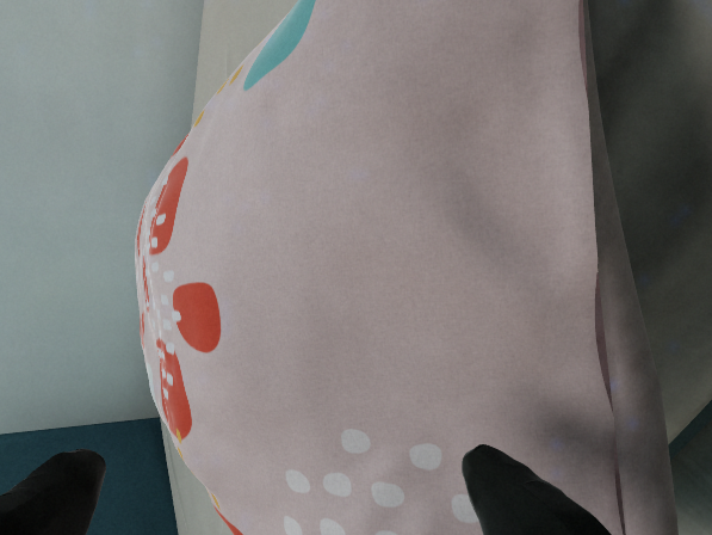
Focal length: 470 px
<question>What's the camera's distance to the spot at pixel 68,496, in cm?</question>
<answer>Approximately 7.7 centimetres.</answer>
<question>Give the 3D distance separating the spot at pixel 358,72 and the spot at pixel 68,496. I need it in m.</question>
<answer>roughly 0.166 metres</answer>
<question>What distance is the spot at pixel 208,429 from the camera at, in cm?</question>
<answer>The spot at pixel 208,429 sits about 25.8 centimetres away.</answer>
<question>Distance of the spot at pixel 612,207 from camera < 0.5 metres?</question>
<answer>Yes.</answer>
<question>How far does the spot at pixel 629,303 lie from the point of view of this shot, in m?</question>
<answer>0.195 metres, roughly.</answer>
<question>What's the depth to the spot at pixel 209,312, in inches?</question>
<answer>The camera is 9.3 inches from the spot at pixel 209,312.</answer>
